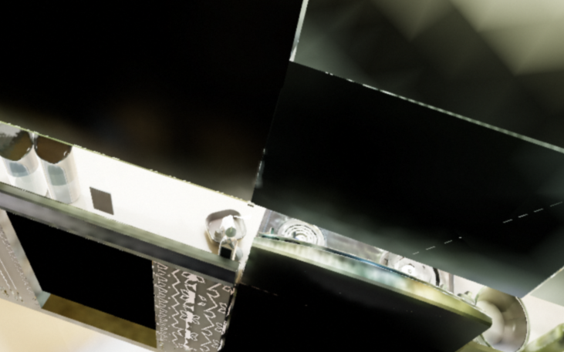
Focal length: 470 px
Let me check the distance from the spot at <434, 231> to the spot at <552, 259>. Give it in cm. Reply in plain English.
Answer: That's roughly 27 centimetres.
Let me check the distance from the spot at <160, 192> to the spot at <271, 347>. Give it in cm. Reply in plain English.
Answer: That's roughly 80 centimetres.
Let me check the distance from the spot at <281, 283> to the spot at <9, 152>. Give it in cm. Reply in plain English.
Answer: That's roughly 95 centimetres.
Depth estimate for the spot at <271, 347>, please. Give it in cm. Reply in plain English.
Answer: Roughly 198 centimetres.
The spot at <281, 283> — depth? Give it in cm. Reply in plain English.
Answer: Close to 155 centimetres.
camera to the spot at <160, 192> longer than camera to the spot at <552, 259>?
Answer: Yep.
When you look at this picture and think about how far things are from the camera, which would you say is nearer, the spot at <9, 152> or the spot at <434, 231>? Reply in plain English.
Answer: The spot at <434, 231>, by the look of it.
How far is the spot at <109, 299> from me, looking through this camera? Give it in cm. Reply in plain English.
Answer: Roughly 209 centimetres from the viewpoint.
